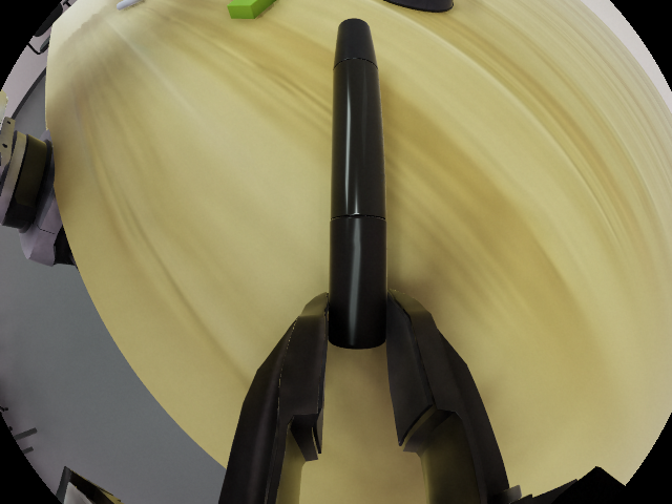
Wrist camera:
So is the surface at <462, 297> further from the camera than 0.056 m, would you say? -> yes
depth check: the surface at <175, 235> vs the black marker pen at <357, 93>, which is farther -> The surface at <175, 235> is the farther one.
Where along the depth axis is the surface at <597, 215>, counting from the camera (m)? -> Looks like 0.114 m.
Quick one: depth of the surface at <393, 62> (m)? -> Somewhere near 0.123 m.
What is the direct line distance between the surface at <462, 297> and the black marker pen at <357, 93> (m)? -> It's about 0.094 m.
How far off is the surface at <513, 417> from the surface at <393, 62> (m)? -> I'd say 0.218 m.
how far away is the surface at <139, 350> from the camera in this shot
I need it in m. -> 0.099 m or so.
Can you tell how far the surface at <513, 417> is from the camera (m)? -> It's about 0.097 m away.
